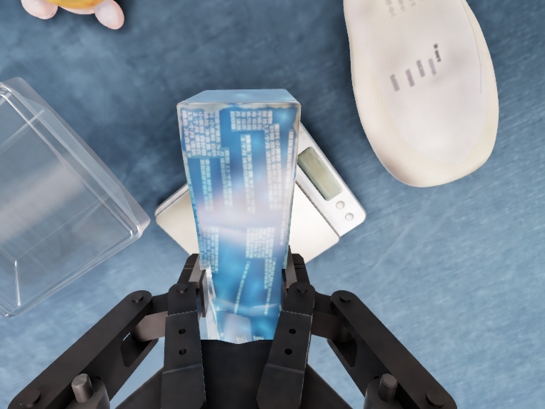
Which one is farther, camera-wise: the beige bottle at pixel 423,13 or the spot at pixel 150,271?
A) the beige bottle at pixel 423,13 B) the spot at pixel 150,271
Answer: B)
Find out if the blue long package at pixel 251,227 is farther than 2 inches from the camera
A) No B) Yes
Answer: B)
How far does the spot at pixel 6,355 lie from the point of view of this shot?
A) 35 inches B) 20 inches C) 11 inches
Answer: C)
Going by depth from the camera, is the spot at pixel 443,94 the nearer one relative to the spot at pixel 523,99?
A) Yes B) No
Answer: A)
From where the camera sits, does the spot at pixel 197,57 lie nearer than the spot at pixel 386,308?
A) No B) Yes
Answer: B)
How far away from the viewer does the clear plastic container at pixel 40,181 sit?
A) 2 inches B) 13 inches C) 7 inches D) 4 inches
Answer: C)
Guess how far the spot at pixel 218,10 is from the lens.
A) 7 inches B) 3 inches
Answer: A)
